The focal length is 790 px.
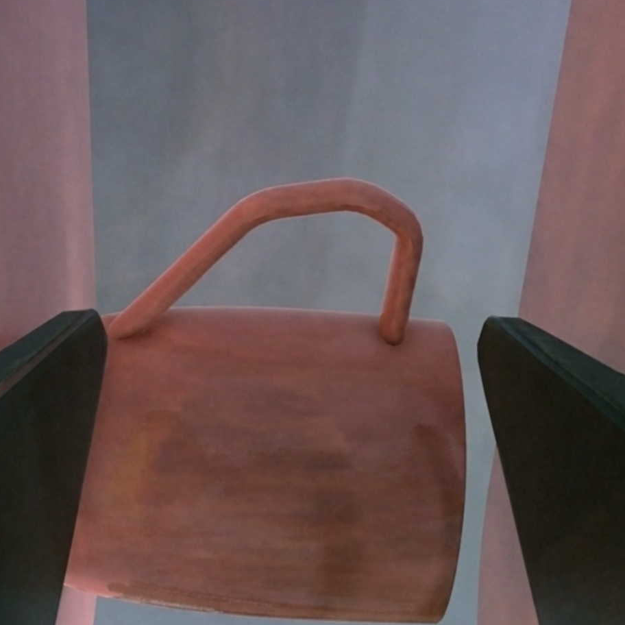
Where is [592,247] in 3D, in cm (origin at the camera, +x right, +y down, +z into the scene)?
(7.7, -1.8, 21.6)

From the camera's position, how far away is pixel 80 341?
13.4cm

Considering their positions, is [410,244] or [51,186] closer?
[410,244]

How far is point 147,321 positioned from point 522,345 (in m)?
0.096

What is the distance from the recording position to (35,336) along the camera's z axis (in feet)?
0.418

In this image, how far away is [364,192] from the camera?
17.7 cm

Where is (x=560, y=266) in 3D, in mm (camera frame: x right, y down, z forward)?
(76, -14, 243)

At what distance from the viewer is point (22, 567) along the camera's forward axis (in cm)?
10.9

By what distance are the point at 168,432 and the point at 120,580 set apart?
3.9 cm

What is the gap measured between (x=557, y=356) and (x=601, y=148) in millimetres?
115

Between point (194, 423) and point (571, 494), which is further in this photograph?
point (194, 423)

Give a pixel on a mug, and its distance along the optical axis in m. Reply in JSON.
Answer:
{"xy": [234, 401], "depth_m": 0.177}

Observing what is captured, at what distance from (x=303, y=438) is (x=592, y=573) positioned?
8.1 cm

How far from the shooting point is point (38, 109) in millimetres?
211

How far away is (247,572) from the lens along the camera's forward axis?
17.8 centimetres

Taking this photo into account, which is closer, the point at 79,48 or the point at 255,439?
the point at 255,439

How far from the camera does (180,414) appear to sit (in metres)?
0.176

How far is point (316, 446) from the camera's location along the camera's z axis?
174 millimetres
